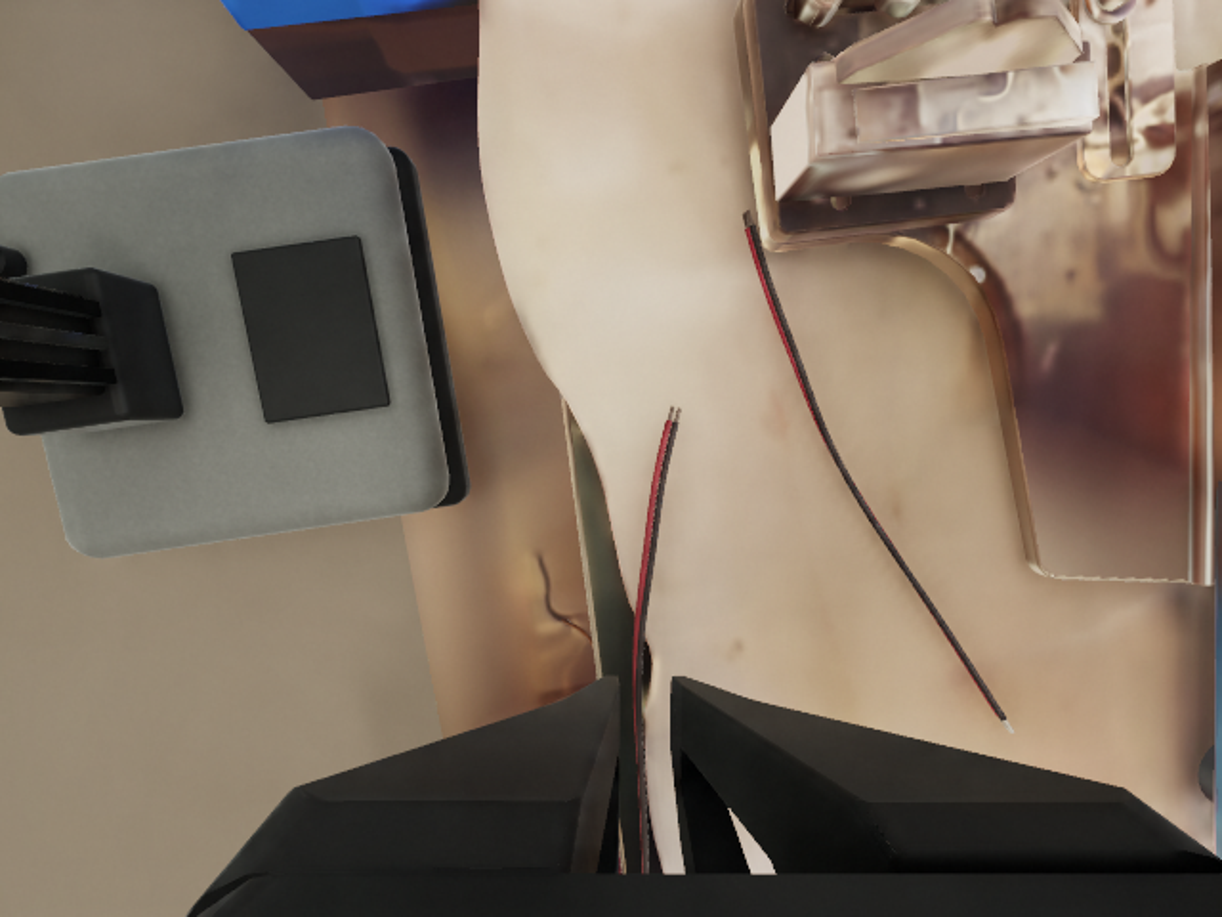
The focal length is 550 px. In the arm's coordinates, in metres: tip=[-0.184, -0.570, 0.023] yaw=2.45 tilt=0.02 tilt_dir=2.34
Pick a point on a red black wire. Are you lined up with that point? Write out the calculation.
Red black wire: at (993, 705)
Where the gripper would land: (634, 644)
Offset right in the image ≈ 0.089 m
Offset up in the image ≈ -0.016 m
Image right, in the arm's axes = (cos(yaw), sin(yaw)) = (cos(2.45), sin(2.45)) = (-0.770, 0.638)
Image up, in the arm's axes = (-sin(yaw), cos(yaw)) = (-0.638, -0.770)
Move = offset right * image right + offset up * image up = 0.089 * (-0.770, 0.638) + (-0.016) * (-0.638, -0.770) = (-0.058, 0.069) m
Target = tip + move = (-0.184, -0.570) + (-0.058, 0.069) = (-0.242, -0.501) m
Distance to move = sqrt((-0.058)^2 + 0.069^2) = 0.090 m
Lined up (within 0.02 m)? 0.090 >= 0.02, so no
